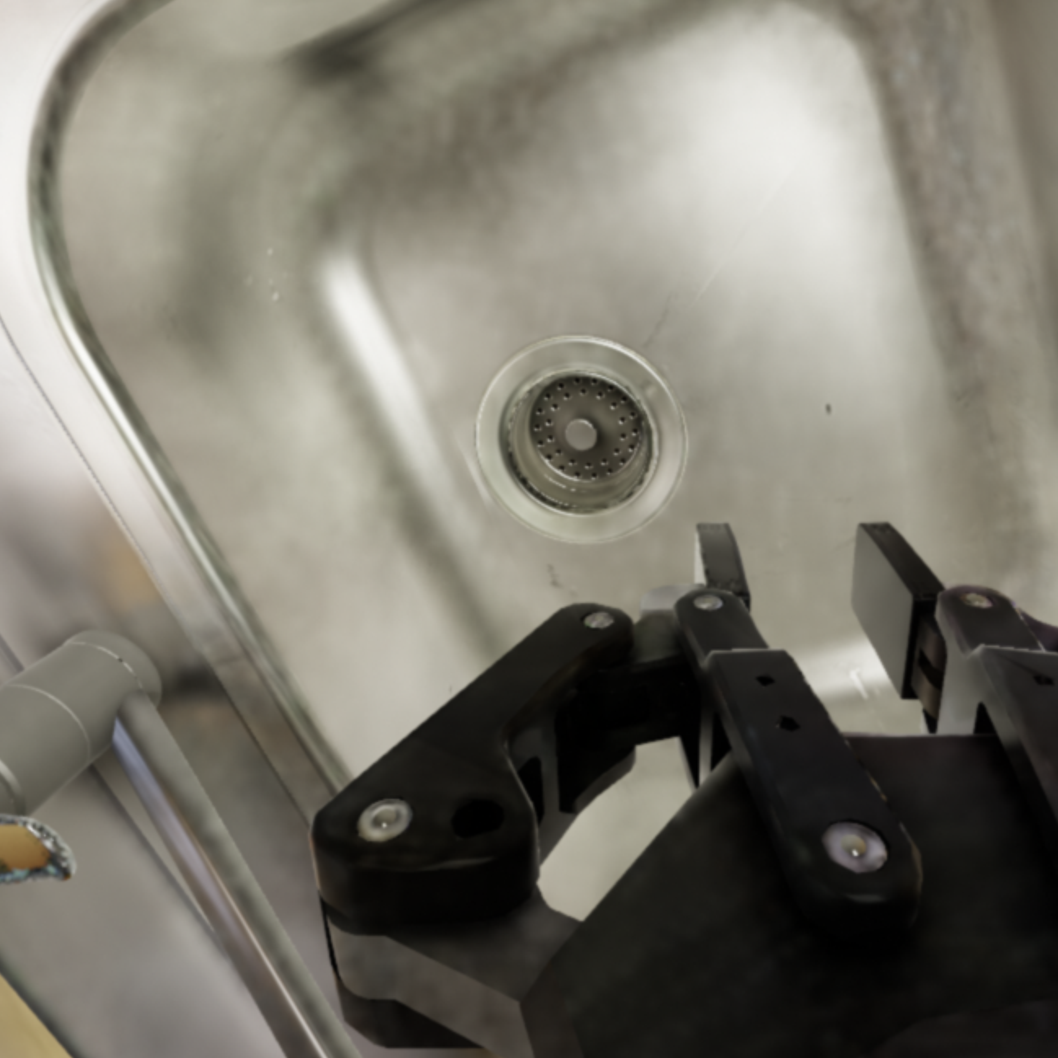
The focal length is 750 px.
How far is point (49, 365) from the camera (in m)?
0.266
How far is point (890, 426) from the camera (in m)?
0.380
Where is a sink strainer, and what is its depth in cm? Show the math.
Position in the image: (589, 439)
Endpoints: (510, 440), (653, 440)
Size in the image = 653 - 510 = 143 px
Real size ~ 8.0 cm
Depth = focal length * real size / size in the image = 750 * 8.0 / 143 = 42.0 cm
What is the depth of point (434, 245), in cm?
38.0
